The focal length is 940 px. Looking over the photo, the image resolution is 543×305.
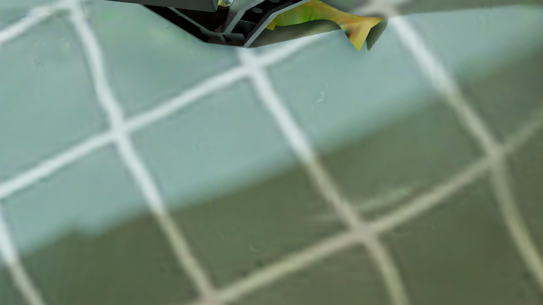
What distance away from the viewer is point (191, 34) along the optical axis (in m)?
0.251

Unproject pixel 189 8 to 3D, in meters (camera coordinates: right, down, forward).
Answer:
(-0.015, -0.026, 0.169)

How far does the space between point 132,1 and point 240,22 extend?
7.9 cm

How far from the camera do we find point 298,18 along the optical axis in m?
0.257

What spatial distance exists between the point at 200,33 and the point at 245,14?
0.061ft

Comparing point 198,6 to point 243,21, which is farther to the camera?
point 243,21

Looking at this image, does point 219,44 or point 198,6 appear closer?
point 198,6

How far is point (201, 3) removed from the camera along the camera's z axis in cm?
16.6

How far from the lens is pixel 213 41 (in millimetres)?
257

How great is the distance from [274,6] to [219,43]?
0.121 ft

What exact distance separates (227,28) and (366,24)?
0.126ft

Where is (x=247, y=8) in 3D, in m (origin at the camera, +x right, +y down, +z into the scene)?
(-0.005, -0.034, 0.220)

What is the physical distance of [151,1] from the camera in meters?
0.169

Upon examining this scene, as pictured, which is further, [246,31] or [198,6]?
[246,31]

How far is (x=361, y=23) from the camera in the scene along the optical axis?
253 mm

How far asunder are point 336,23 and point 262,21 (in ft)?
0.088

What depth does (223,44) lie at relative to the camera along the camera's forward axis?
0.256 meters

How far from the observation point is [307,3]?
0.845 ft

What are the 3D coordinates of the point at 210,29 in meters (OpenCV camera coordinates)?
(-0.016, -0.032, 0.246)

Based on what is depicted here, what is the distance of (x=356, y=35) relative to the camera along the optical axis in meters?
0.252

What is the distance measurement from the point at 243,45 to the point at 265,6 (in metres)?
0.023
